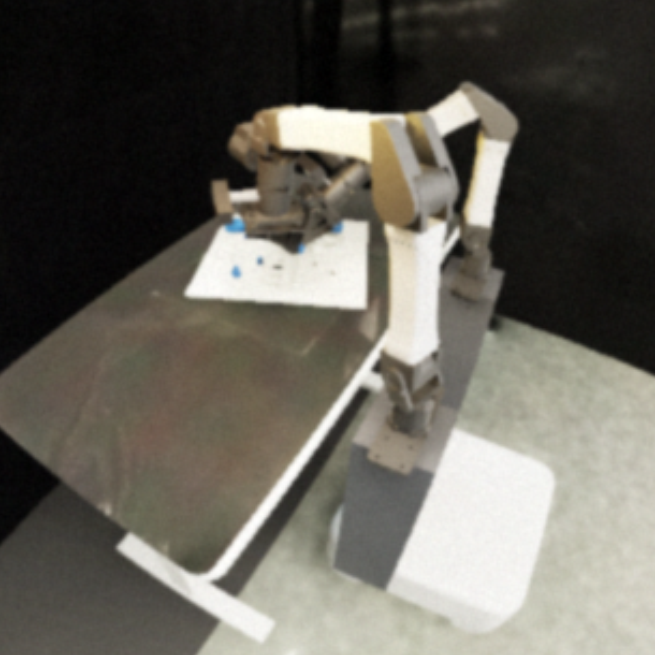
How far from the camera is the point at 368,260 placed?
3.774 feet

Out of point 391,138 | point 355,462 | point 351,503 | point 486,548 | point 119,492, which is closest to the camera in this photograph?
point 391,138

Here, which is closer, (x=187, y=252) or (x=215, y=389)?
(x=215, y=389)

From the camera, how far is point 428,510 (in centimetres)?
120.8

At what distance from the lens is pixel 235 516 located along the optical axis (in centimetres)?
63.0

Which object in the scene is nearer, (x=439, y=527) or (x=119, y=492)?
(x=119, y=492)

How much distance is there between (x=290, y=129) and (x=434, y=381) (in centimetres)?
42.3

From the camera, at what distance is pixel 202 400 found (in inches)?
31.21

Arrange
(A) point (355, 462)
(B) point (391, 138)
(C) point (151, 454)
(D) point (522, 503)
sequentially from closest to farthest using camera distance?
(B) point (391, 138) → (C) point (151, 454) → (A) point (355, 462) → (D) point (522, 503)

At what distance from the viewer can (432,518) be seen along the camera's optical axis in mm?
1187

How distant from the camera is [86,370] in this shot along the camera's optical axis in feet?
2.733

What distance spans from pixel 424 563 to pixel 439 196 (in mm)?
916

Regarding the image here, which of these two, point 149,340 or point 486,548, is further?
point 486,548

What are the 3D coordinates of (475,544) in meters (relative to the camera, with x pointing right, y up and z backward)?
(0.388, -0.550, -1.128)

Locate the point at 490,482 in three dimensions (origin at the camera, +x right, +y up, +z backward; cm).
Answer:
(46.6, -43.0, -127.8)

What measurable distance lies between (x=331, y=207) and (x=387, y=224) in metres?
0.444

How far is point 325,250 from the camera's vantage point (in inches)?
45.38

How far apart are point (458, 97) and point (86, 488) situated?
939mm

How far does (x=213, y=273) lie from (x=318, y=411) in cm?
45.7

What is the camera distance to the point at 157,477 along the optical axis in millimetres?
669

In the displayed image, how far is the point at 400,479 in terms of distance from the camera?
747 mm

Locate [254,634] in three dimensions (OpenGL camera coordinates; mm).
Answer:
(-183, -804, -1092)

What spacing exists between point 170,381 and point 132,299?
28.4cm
